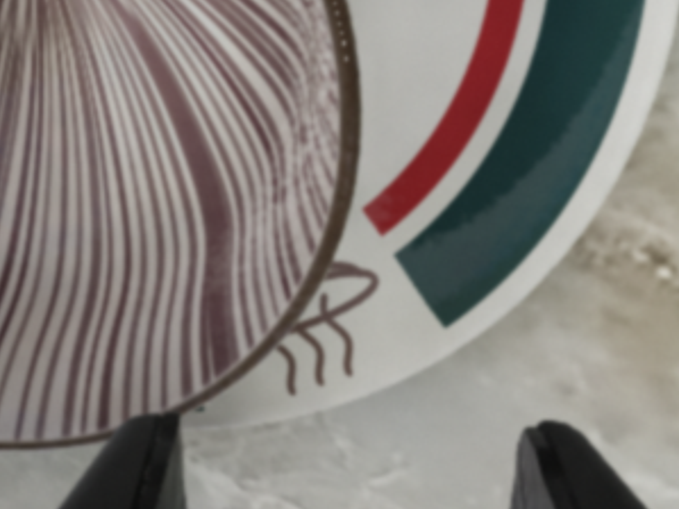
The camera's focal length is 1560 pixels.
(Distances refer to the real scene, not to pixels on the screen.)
- dist the point at (132, 423) to the point at (493, 151): 4.4 in
- the point at (71, 94) to the point at (139, 135) dist: 0.5 in
- real distance the point at (7, 201) to the point at (85, 260): 0.6 in
